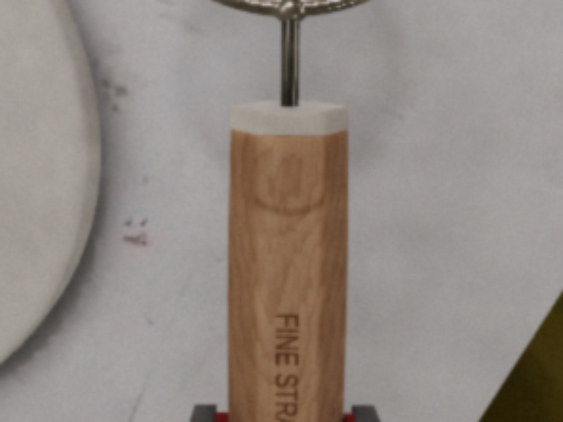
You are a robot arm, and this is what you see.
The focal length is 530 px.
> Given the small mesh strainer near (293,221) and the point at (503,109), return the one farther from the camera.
Looks like the point at (503,109).
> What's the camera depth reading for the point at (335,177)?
Estimated at 3.7 inches.
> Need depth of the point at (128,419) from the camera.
Close to 8.0 inches.
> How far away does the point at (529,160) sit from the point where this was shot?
About 6.8 inches.
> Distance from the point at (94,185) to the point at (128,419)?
About 3.7 inches.
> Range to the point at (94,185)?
About 6.5 inches.
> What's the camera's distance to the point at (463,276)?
About 7.3 inches from the camera.
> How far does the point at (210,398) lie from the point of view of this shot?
The depth is 7.9 inches.
